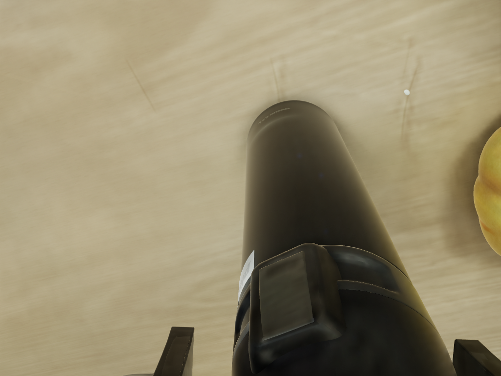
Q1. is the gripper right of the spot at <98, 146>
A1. Yes

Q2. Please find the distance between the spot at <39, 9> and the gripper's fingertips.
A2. Around 10 inches

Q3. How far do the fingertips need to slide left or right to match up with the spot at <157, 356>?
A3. Left 4 inches

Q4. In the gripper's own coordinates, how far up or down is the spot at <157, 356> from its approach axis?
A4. Down 5 inches

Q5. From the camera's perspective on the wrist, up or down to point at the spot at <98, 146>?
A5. Up

